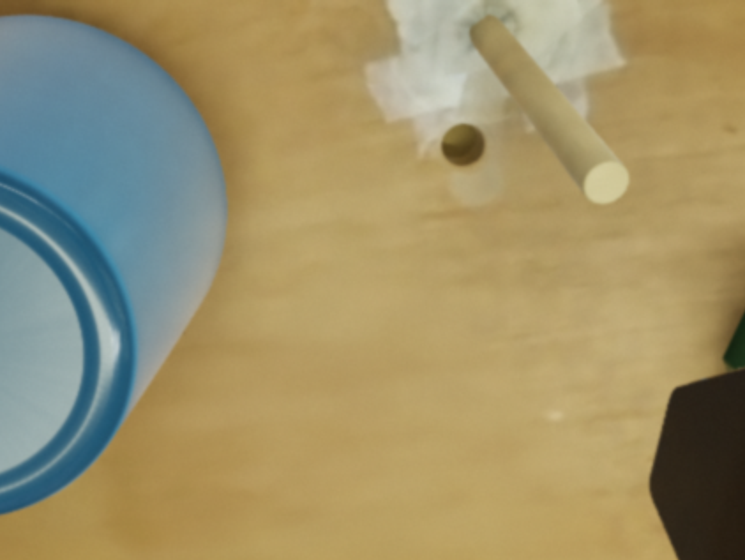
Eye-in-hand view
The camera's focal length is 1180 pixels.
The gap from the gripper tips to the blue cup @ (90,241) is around 62 mm.
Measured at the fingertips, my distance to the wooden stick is 126 mm.
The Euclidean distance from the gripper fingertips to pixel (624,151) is 161 mm.
